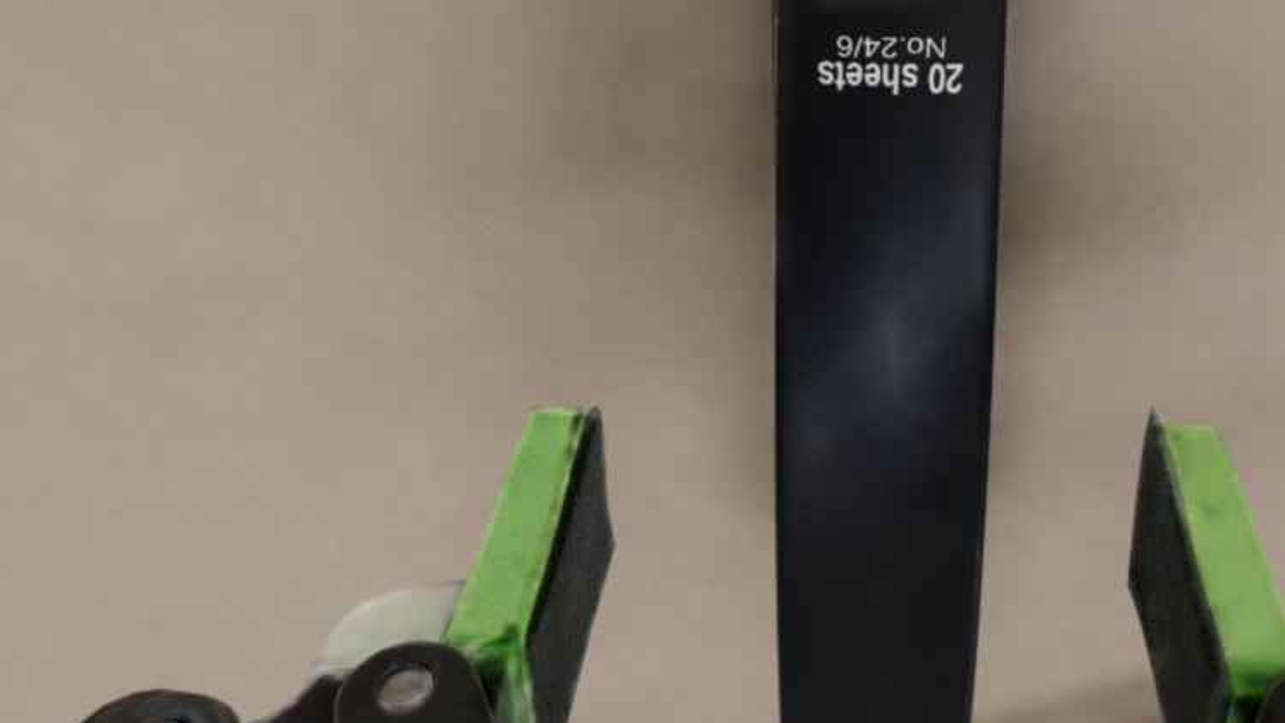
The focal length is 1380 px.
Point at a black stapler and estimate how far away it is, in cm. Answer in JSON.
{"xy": [853, 474], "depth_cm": 17.7}
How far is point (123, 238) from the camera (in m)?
0.225
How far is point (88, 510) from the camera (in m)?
0.254
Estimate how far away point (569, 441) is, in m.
0.147
